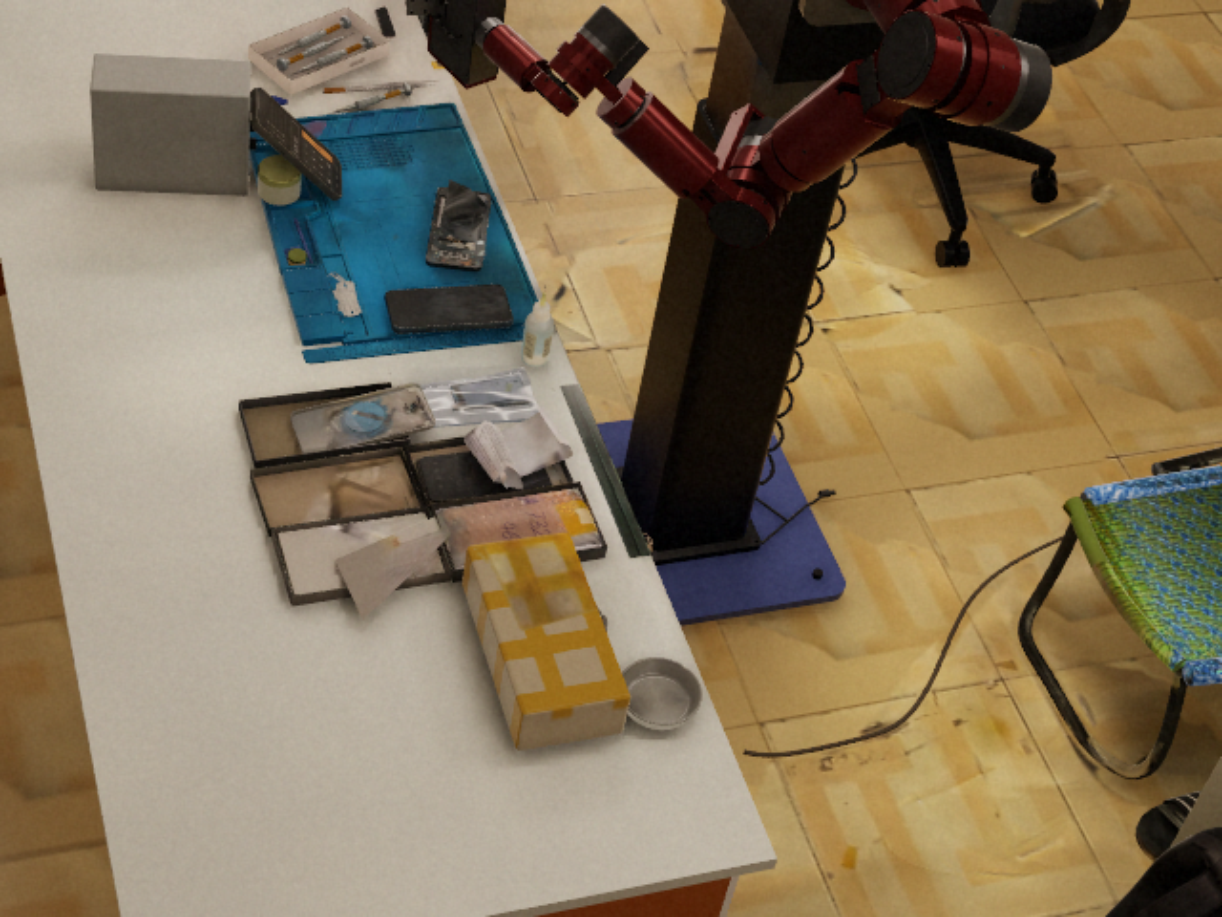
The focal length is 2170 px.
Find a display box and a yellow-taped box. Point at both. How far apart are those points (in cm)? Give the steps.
Display box: pixel (316, 486), depth ≈ 241.4 cm
Yellow-taped box: pixel (566, 660), depth ≈ 221.1 cm
Gap in the image plane ≈ 33.2 cm
Depth gap = 241.4 − 221.1 = 20.3 cm
Total distance = √(gap in the image plane² + depth gap²) = √(33.2² + 20.3²) = 38.9 cm
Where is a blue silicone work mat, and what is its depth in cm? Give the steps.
Position in the image: (419, 138)
Edges: (273, 244), (505, 218)
Size in the image = √((505 − 273)² + (244 − 218)²) = 233 px
Real size ≈ 30.2 cm
Distance from the camera = focal length × real size ÷ size in the image = 2170 × 30.2 ÷ 233 = 281.3 cm
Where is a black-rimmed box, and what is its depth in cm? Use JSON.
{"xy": [583, 554], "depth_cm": 238.2}
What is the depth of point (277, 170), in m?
2.703
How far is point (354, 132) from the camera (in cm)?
285.1
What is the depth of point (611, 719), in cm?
220.6
